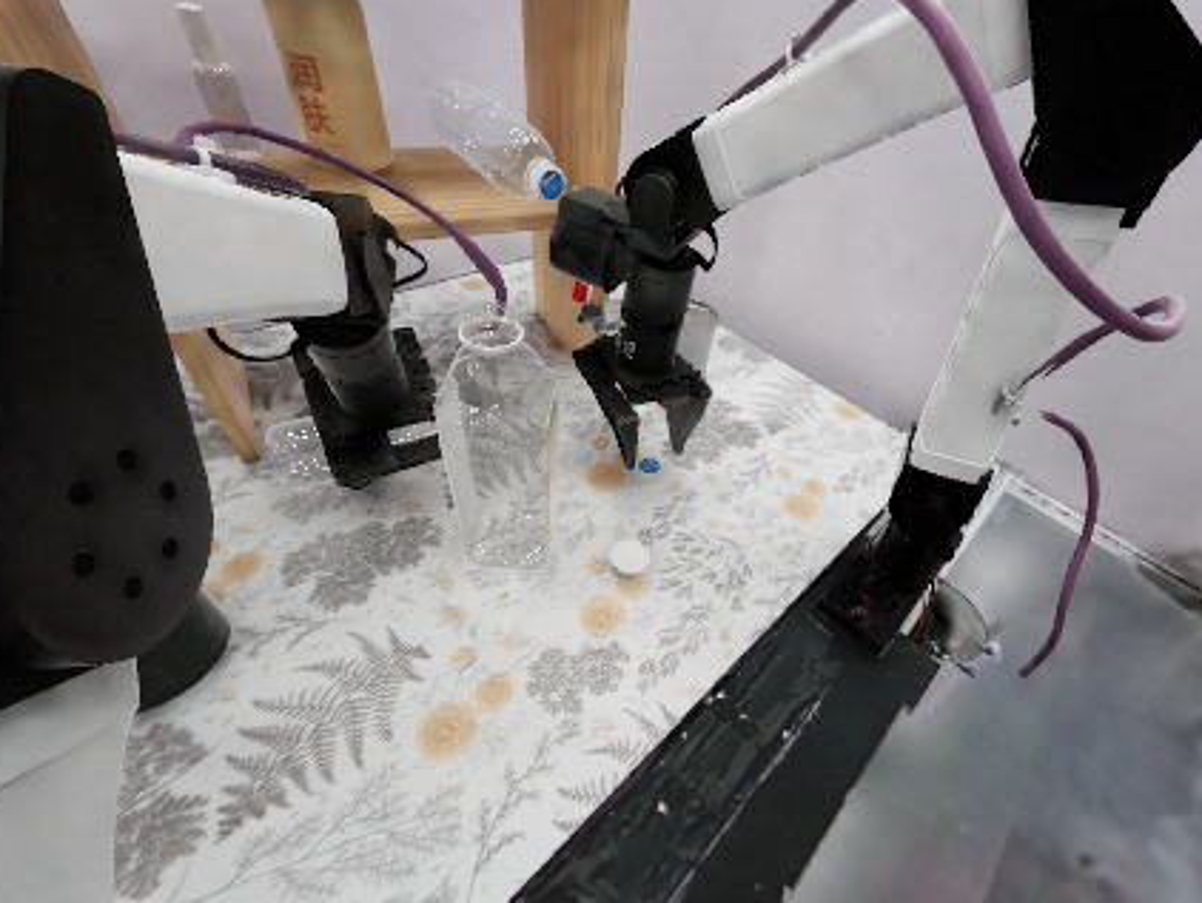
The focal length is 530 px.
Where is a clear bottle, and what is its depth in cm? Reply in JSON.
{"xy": [215, 92], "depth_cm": 45.3}
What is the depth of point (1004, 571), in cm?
57.8
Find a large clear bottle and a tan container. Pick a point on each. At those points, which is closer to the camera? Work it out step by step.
Large clear bottle: at (491, 497), depth ≈ 40.2 cm
Tan container: at (343, 123), depth ≈ 47.8 cm
Comparison: 40.2 < 47.8
Answer: large clear bottle
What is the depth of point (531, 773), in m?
0.38
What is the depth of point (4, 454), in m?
0.10
